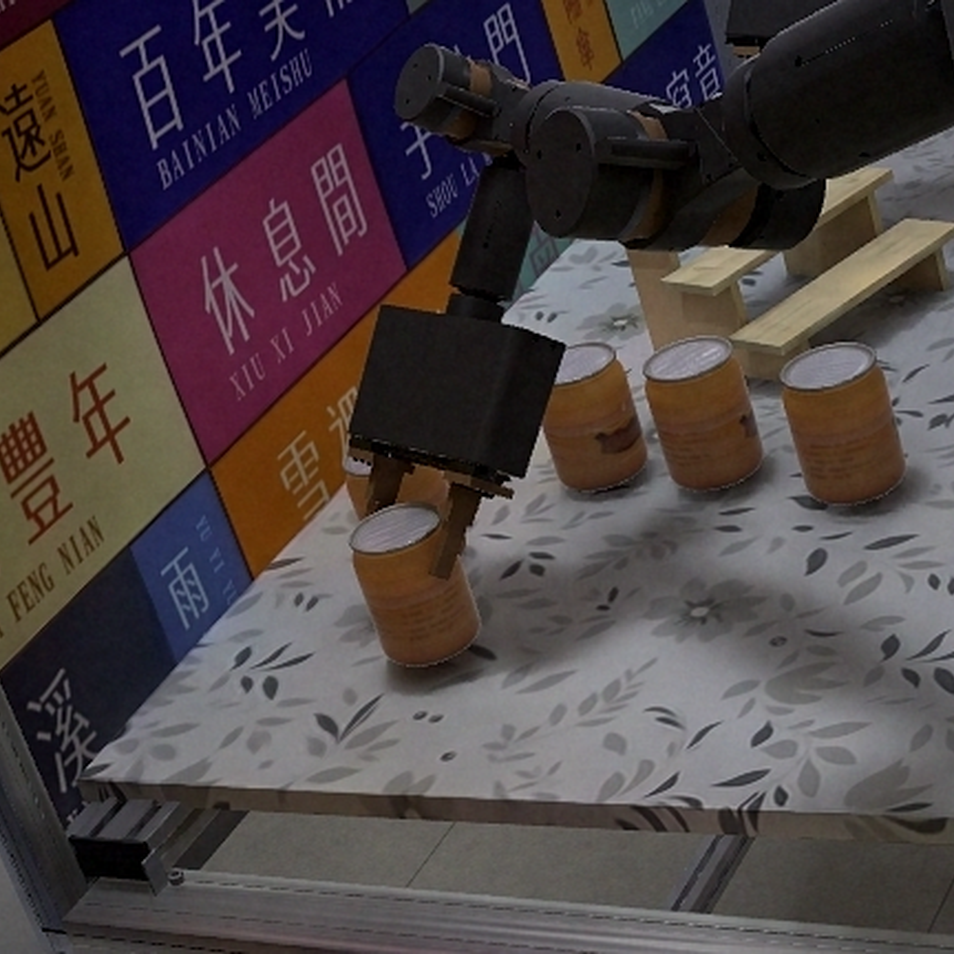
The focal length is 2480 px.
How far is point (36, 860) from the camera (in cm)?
152.7
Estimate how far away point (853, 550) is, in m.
1.54
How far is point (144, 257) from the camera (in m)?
1.68
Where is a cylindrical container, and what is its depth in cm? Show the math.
Position in the image: (842, 447)
Edges: (823, 347), (862, 503)
Span in the image = √((862 - 823)² + (503 - 347)²) = 161 px
Actual span ≈ 10.5 cm
Distance from the camera = focal length · actual span / span in the image = 2480 · 10.5 / 161 = 161.7 cm
